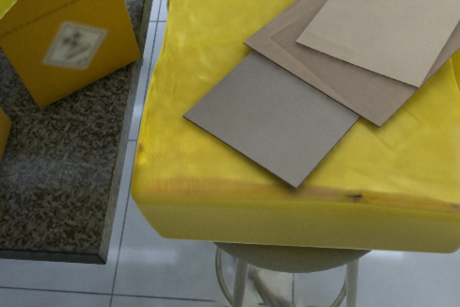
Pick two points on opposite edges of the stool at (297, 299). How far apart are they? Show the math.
True size ≈ 27.6 cm
Edges: (224, 296), (356, 303)
Apparent size = √((356 - 224)² + (303 - 296)²) = 132 px
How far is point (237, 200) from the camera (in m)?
0.581
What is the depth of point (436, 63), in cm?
62.7
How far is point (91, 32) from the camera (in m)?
0.710
